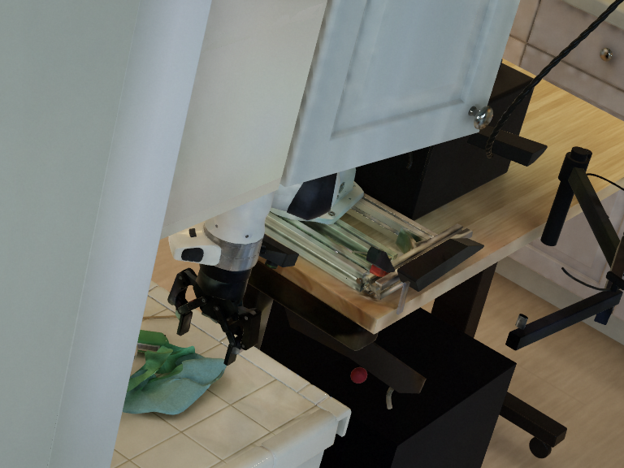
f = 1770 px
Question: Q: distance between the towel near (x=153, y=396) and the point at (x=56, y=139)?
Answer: 0.93 meters

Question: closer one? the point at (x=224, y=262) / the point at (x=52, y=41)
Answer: the point at (x=52, y=41)

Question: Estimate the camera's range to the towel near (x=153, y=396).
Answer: 2.56 meters

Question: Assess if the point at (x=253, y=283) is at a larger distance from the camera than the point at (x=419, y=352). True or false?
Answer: false

